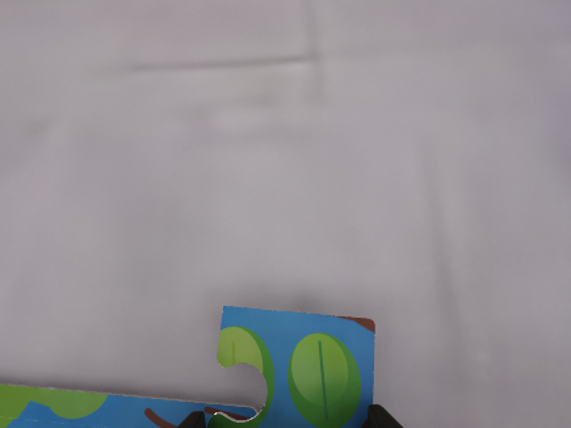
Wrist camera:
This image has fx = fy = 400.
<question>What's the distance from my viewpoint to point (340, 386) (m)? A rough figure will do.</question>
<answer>Approximately 0.10 metres.</answer>
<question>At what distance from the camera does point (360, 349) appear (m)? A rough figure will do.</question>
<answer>Point (360, 349) sits about 0.11 metres away.</answer>
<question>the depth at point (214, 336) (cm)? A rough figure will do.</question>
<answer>The depth is 16 centimetres.</answer>
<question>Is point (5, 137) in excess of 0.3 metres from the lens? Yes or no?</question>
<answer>No</answer>
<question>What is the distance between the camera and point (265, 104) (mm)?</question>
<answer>Estimated at 185 millimetres.</answer>
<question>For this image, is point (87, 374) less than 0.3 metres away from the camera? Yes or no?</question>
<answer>Yes</answer>
